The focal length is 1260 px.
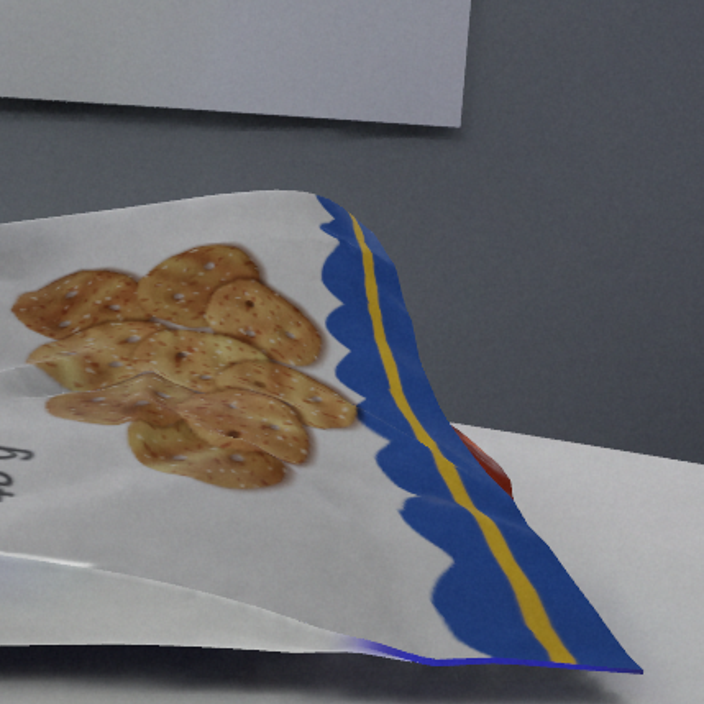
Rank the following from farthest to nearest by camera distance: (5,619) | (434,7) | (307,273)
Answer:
(434,7)
(307,273)
(5,619)

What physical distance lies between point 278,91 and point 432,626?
4.858 ft

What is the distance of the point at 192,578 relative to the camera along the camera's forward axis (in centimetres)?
15.9

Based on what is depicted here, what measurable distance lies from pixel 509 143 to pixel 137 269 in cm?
164.0

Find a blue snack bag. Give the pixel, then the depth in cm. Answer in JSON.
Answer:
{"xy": [27, 383], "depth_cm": 20.5}

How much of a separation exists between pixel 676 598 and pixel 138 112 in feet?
4.531

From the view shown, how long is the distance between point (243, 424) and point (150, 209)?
3.07 inches

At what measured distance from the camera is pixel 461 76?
1748 millimetres

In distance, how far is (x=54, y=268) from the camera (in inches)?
9.52

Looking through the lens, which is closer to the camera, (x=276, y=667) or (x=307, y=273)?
(x=276, y=667)

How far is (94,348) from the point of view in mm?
217

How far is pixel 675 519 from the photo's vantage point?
0.278 metres

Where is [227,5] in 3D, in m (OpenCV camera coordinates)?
(-0.155, -0.422, 1.547)

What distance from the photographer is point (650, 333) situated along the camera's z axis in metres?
2.032

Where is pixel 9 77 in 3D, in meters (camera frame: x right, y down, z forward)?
(-0.391, -0.312, 1.413)

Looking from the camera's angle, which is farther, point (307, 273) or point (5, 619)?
point (307, 273)

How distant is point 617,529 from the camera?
26.7 centimetres

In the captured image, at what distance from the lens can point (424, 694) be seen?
0.173 meters
